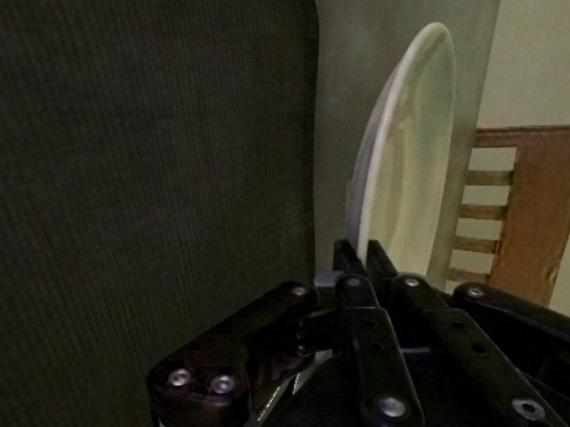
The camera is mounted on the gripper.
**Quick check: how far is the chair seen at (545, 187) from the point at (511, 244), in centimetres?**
10.6 centimeters

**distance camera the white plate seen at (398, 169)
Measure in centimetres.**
23.0 centimeters

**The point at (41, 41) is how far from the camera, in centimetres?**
12.2 centimeters

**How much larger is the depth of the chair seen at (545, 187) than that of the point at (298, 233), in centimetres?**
36.4 centimeters

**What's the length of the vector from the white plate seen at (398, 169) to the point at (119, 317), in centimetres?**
17.0 centimeters

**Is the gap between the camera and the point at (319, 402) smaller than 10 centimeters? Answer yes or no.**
Yes

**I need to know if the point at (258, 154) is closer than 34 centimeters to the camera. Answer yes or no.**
Yes

